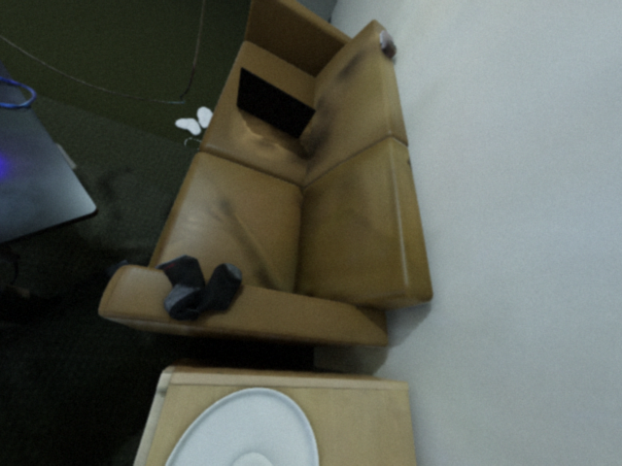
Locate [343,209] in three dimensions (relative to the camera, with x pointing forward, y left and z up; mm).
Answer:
(820, -113, 85)

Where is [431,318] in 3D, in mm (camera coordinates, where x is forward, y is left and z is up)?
(614, -316, -224)

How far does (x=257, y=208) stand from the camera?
918 millimetres

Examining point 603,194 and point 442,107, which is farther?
point 442,107

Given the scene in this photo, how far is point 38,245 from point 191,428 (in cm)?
110.5

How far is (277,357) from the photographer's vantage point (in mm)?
1173

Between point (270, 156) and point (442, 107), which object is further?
point (270, 156)

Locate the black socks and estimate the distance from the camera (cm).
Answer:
[201, 298], 48.8 cm

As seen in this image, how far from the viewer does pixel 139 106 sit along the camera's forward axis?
1.399m

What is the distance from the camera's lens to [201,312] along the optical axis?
484 mm

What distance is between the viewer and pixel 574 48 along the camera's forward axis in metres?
0.481

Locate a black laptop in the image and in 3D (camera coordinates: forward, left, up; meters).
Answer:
[256, 92], at (0.970, 0.232, 0.590)

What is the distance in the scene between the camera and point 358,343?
63.5 cm

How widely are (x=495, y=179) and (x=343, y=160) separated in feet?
1.707

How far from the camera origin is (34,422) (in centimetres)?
75.0

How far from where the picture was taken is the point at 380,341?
2.176 feet

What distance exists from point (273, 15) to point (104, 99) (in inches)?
42.40

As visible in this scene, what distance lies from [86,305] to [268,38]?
165.1 centimetres

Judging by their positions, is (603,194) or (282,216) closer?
(603,194)
